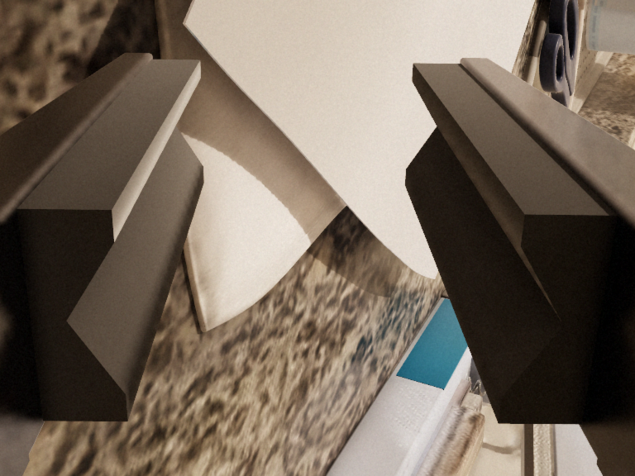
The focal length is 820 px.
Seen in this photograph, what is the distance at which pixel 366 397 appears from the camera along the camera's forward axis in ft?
1.216

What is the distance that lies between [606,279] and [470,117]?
0.033 metres

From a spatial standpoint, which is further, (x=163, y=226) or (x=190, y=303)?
(x=190, y=303)

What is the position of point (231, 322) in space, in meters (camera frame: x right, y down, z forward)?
(-0.025, 0.025, 0.239)

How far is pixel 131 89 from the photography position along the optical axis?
0.106m

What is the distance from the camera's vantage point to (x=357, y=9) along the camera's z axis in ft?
0.749

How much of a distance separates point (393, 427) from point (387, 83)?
0.548ft

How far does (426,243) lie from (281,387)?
96 mm

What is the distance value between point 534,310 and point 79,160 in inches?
1.75

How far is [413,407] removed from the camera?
0.374 m

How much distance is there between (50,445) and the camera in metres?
0.175

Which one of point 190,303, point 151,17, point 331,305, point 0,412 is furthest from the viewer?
point 331,305

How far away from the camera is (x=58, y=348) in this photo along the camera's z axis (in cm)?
7.0

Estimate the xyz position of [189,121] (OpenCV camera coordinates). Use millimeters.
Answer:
(-30, -27, 192)

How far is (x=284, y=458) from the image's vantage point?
297mm

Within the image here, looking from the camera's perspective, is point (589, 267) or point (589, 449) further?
point (589, 449)

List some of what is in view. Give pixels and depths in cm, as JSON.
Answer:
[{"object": "blue handled scissors", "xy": [564, 12], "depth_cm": 52.1}]

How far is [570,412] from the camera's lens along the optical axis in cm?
7.4
